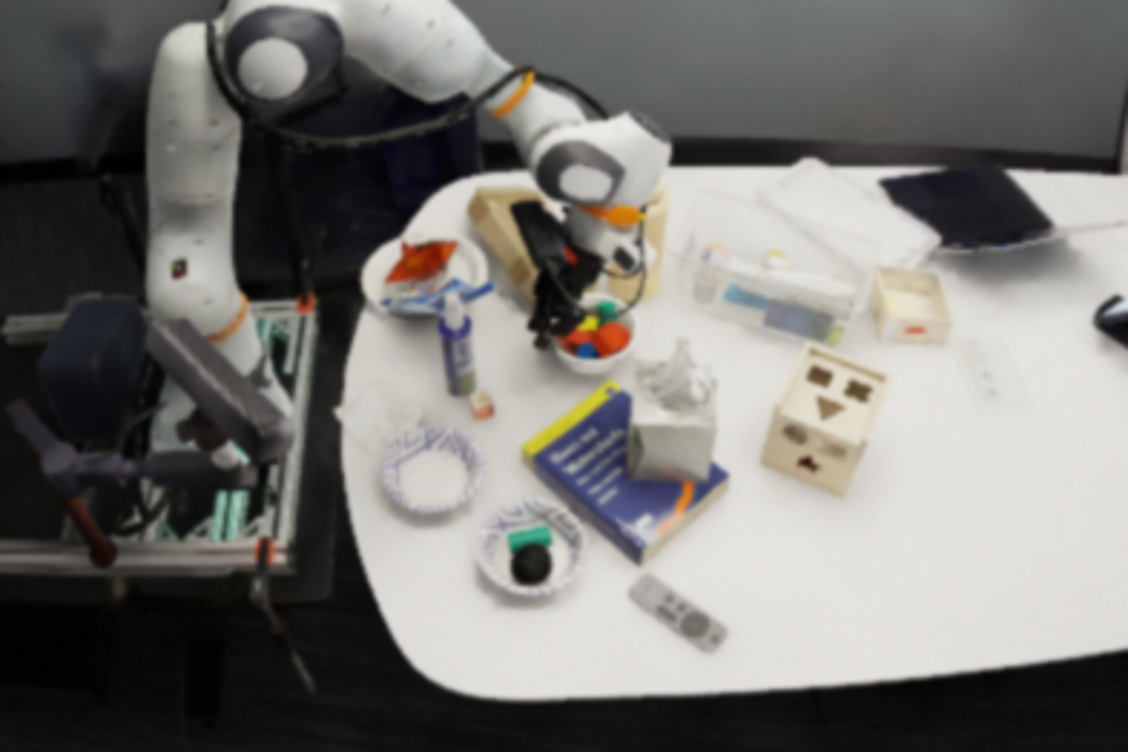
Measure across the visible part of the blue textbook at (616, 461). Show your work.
Actual size: about 24.3 cm
Opposite edges: (564, 416), (687, 524)
Size in pixels = sqrt((687 - 564)^2 + (524 - 416)^2) = 164 px
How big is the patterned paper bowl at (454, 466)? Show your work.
Actual size: about 14.9 cm
Opposite edges: (382, 469), (485, 469)
Size in pixels = 485 - 382 = 103 px
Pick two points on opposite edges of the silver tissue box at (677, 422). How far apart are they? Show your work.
Actual size: about 11.2 cm
Opposite edges: (631, 418), (717, 426)
Size in pixels = sqrt((717 - 631)^2 + (426 - 418)^2) = 86 px
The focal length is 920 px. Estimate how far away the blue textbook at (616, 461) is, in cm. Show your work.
Depth = focal length * actual size / size in pixels = 920 * 24.3 / 164 = 136.3 cm
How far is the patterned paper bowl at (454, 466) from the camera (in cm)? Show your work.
Depth = focal length * actual size / size in pixels = 920 * 14.9 / 103 = 133.1 cm
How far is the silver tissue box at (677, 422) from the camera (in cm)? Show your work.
Depth = focal length * actual size / size in pixels = 920 * 11.2 / 86 = 119.8 cm
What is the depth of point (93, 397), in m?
1.141
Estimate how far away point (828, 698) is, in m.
1.885
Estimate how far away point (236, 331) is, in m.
1.095
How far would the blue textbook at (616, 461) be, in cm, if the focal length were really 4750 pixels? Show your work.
Depth = focal length * actual size / size in pixels = 4750 * 24.3 / 164 = 703.8 cm
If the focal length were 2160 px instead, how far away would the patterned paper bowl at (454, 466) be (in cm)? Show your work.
Depth = focal length * actual size / size in pixels = 2160 * 14.9 / 103 = 312.5 cm
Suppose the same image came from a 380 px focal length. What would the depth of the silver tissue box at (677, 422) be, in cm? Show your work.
Depth = focal length * actual size / size in pixels = 380 * 11.2 / 86 = 49.5 cm
